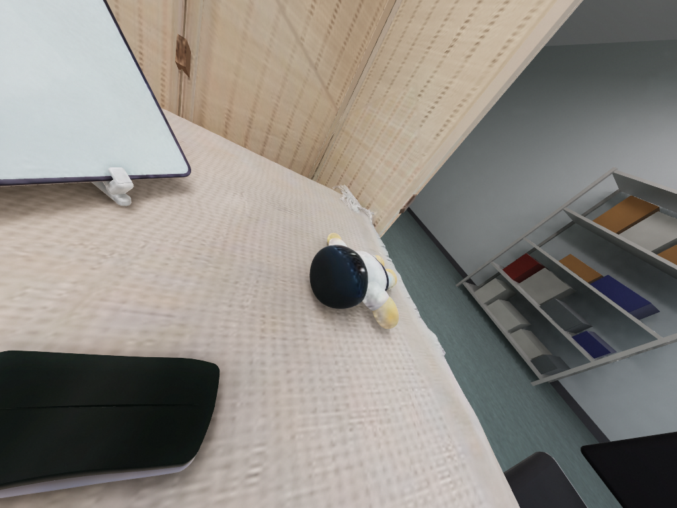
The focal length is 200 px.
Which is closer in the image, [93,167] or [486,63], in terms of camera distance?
[93,167]

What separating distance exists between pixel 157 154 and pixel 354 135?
0.617 meters

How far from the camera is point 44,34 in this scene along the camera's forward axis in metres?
0.182

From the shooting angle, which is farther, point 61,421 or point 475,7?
point 475,7

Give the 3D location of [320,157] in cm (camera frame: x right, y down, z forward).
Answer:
(-7.7, -41.2, 84.4)

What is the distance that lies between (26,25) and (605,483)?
155.1 cm

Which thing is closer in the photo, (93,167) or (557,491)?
(93,167)

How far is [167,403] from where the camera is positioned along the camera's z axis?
0.122 metres

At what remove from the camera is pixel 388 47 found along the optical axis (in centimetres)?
60.9

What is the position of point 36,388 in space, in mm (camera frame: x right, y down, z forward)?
(-156, 70, 103)

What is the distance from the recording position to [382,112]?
2.016 feet

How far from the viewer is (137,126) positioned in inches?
9.15

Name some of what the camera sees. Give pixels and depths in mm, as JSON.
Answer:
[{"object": "doll", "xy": [361, 274], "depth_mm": 241}, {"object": "folding stand", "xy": [121, 179], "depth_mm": 203}, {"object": "black block", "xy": [88, 399], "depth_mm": 108}]

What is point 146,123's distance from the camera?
0.241 meters

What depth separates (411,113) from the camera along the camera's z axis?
537 millimetres

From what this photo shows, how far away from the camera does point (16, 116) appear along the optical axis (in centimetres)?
16.1

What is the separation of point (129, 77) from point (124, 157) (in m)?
0.104

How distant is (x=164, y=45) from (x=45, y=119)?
435 mm
